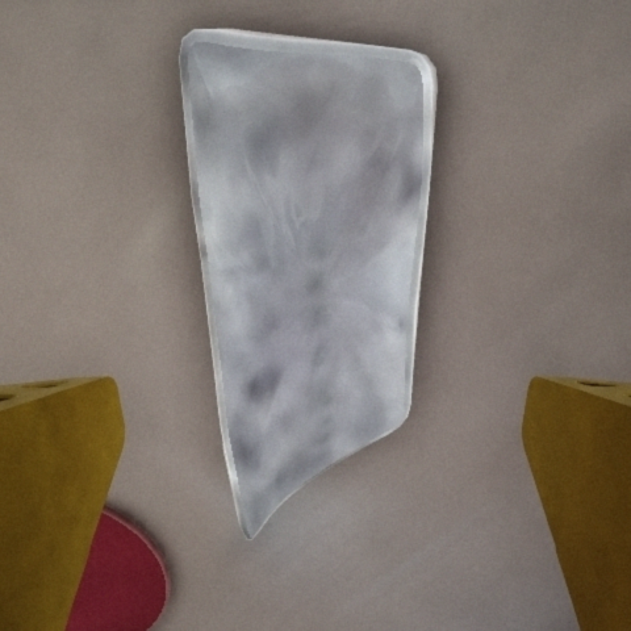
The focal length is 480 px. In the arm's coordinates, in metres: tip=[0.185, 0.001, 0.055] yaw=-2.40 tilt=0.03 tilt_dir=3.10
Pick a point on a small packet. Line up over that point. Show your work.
Small packet: pixel (274, 254)
Going straight down, the gripper lands at: (322, 325)
Gap right in the picture: about -0.011 m
Gap up in the picture: about 0.019 m
Picture right, in the arm's axes = (cos(yaw), sin(yaw)) = (cos(-2.40), sin(-2.40)) = (-0.737, -0.675)
Picture up, in the arm's axes = (-sin(yaw), cos(yaw)) = (0.675, -0.737)
Move = gap right * picture right + gap up * picture up = -0.011 * (-0.737, -0.675) + 0.019 * (0.675, -0.737) = (0.021, -0.007) m
Target = tip + move = (0.185, 0.001) + (0.021, -0.007) = (0.206, -0.006) m
Distance to move = sqrt(0.021^2 + (-0.007)^2) = 0.022 m
Already lined up (within 0.02 m)? 0.022 >= 0.02, so no
